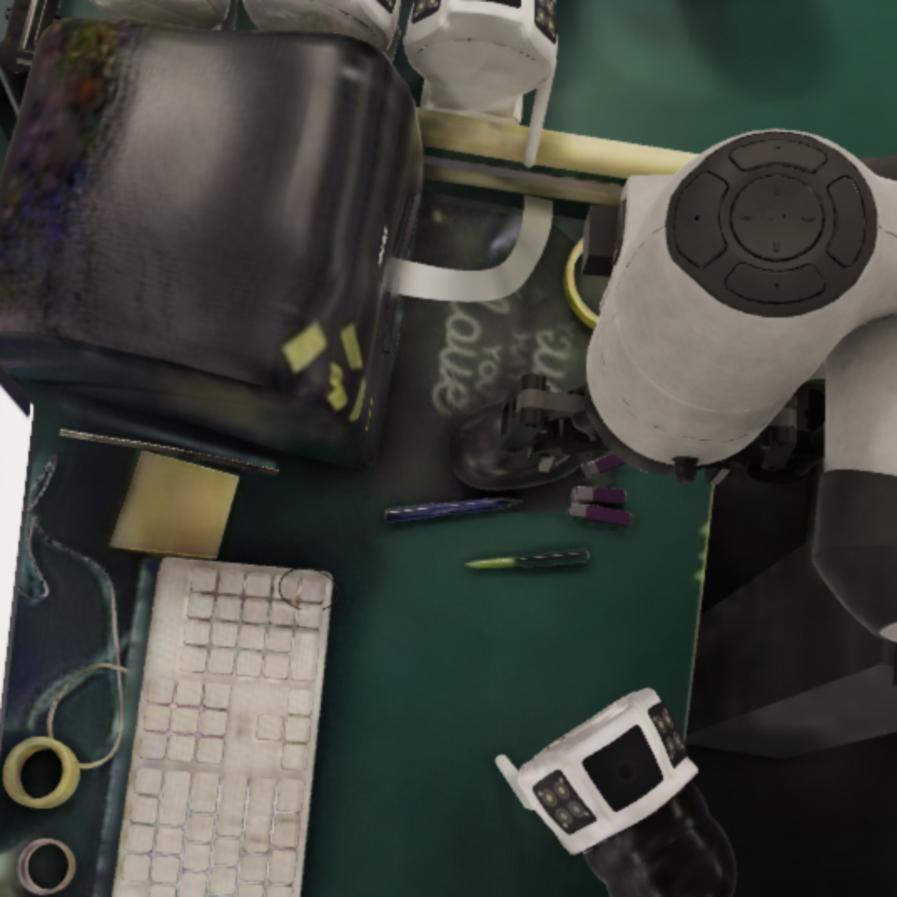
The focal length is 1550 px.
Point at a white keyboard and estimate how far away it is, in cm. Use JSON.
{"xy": [184, 784], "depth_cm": 103.5}
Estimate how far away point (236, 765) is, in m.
1.05
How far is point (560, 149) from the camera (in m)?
1.15
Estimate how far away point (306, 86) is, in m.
1.01
